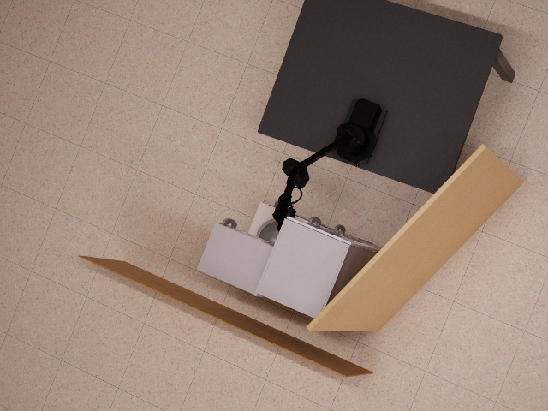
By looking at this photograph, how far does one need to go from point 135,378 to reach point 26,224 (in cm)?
87.9

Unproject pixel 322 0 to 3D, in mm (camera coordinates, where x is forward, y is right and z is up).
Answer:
(4684, 183, 774)

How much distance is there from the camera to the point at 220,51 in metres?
5.437

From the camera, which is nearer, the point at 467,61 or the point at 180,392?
the point at 467,61

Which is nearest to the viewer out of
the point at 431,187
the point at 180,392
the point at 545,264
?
the point at 431,187

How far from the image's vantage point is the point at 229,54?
213.52 inches

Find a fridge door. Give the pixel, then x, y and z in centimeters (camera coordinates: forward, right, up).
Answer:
[326,232], at (432.2, 18.3, -9.4)

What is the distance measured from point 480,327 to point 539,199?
56.0 centimetres

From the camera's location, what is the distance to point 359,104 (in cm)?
454.7

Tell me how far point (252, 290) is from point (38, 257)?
1560 millimetres

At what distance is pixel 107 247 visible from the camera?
5516 mm

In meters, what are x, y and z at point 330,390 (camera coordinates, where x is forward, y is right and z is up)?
(5.135, 0.232, -0.767)

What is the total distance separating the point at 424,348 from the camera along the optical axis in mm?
5030

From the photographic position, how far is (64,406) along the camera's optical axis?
216.74 inches

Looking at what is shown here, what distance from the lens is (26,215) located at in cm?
565.9

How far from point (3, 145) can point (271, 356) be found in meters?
1.620

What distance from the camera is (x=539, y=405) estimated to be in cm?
486.7

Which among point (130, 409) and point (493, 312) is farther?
point (130, 409)
